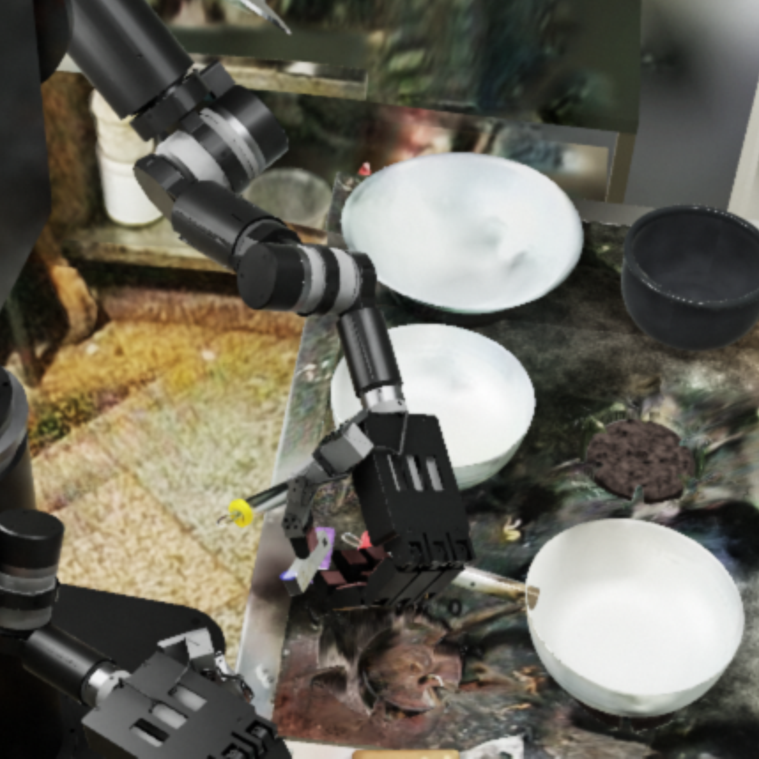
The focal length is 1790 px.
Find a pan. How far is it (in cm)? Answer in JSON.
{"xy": [597, 620], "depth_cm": 206.8}
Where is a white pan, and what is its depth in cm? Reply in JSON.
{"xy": [407, 211], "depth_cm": 249.0}
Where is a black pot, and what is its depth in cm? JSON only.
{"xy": [680, 260], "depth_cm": 250.6}
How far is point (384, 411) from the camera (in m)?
1.819
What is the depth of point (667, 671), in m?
2.024
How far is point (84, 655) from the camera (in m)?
1.748
